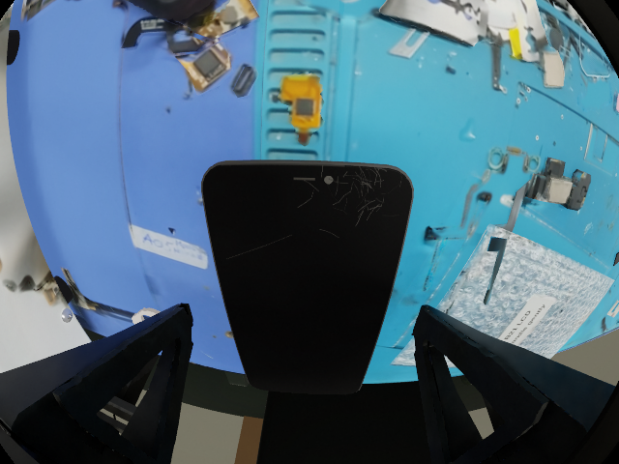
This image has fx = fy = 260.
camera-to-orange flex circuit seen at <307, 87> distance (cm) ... 6.7
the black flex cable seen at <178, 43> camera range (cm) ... 6.1
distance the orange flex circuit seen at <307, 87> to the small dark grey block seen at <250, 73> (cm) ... 1.8
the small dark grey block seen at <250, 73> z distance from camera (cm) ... 6.7
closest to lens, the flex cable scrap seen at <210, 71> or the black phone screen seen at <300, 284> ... flex cable scrap
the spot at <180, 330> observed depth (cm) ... 8.2
